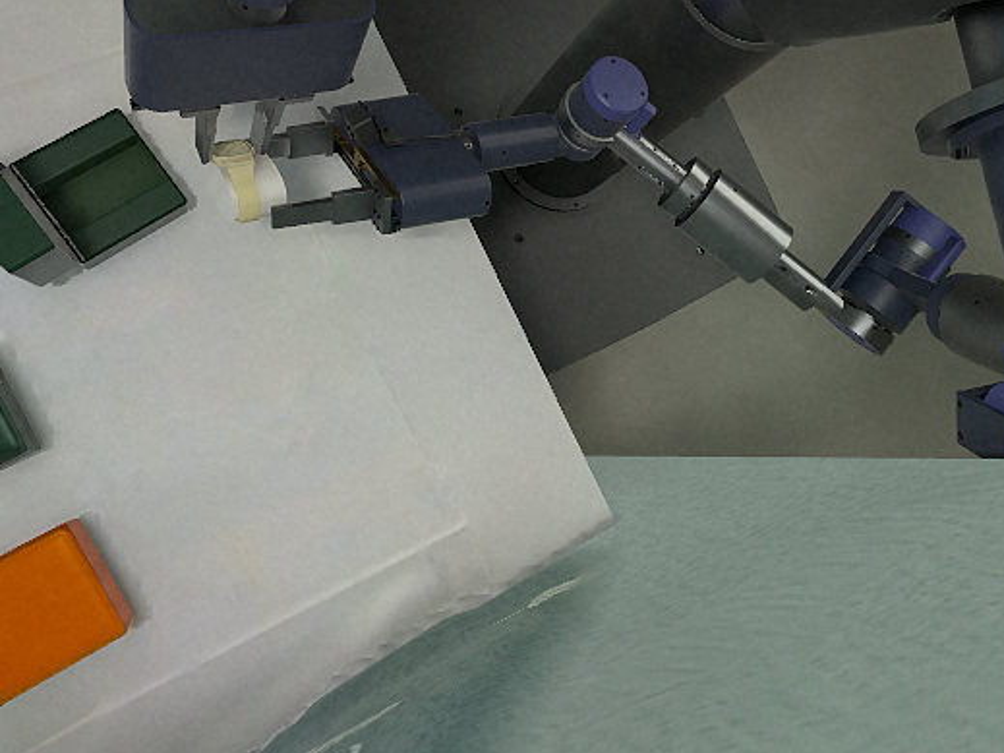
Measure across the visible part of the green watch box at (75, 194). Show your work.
Actual size ≈ 11.0 cm
Endpoints: (50, 141), (106, 259)
Apparent size = √((106 - 50)² + (259 - 141)²) = 131 px
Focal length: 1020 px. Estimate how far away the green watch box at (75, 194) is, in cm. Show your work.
Depth = focal length · actual size / apparent size = 1020 · 11.0 / 131 = 85.6 cm
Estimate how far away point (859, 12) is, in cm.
70.3
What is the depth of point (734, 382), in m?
1.957
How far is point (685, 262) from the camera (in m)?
1.507
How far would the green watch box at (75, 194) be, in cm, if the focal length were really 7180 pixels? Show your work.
Depth = focal length · actual size / apparent size = 7180 · 11.0 / 131 = 602.9 cm
